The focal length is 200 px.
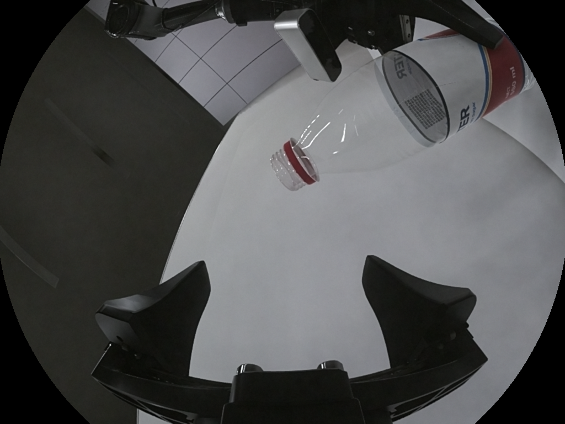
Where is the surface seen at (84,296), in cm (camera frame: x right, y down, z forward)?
(-157.3, 66.7, 88.6)

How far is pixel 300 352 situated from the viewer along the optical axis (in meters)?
0.20

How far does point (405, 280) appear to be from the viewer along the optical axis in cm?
7.5

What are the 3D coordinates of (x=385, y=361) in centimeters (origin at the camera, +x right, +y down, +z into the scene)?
(10.3, 14.9, 13.8)

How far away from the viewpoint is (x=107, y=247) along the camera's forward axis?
4.173 ft

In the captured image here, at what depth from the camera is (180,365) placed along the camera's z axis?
63mm

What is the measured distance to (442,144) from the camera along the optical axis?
0.746ft

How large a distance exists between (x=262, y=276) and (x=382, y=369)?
242 mm

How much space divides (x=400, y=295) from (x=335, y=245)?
20.2 centimetres

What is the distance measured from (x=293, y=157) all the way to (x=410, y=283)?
0.289 ft

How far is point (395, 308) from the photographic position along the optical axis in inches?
2.90

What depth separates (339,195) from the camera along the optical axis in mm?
324

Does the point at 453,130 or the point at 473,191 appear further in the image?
the point at 473,191

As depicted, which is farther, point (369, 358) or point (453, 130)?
point (369, 358)

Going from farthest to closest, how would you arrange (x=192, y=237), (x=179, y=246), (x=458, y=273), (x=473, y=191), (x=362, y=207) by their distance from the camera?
1. (x=179, y=246)
2. (x=192, y=237)
3. (x=362, y=207)
4. (x=473, y=191)
5. (x=458, y=273)

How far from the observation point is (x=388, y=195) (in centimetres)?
25.6

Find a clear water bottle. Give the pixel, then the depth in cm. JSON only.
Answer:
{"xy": [409, 120], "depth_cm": 7.1}

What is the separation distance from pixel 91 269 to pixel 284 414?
77.18 inches
